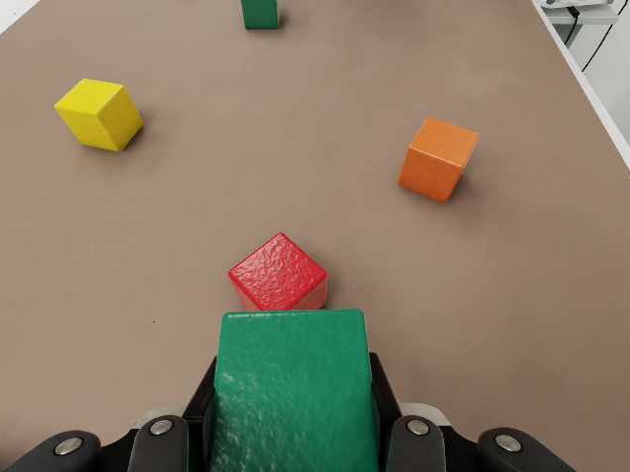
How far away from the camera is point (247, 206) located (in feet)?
1.046

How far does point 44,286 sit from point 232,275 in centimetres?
17.2

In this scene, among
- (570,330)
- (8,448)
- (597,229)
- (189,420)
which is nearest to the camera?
(189,420)

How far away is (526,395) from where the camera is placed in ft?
0.758

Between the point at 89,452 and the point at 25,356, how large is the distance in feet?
0.772

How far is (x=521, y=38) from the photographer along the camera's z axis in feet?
1.589

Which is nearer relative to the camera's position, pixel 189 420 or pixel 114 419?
pixel 189 420

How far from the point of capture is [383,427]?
90 millimetres

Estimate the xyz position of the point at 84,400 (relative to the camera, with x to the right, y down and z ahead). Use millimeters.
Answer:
(-156, 111, 227)

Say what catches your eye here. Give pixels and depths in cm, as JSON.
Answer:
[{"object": "orange block", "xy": [441, 165], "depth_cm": 28.9}, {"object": "yellow block", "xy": [105, 111], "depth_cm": 32.6}]

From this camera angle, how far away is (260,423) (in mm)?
97

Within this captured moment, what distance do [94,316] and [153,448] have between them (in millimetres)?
229

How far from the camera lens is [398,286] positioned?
27.4 centimetres

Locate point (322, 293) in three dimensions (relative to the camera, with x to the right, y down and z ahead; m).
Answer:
(0.005, 0.041, 0.243)

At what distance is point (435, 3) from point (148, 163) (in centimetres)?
50.6

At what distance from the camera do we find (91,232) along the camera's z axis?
0.990ft

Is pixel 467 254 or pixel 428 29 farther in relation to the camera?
pixel 428 29

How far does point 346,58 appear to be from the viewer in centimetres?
45.7
